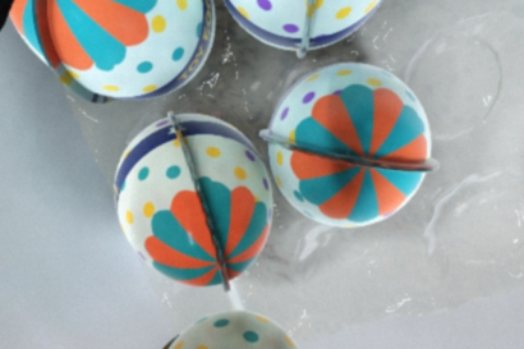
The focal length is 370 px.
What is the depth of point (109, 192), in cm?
15.6
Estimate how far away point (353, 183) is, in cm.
8.2
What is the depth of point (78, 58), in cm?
8.0
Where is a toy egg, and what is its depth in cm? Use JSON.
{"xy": [207, 219], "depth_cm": 8.7}
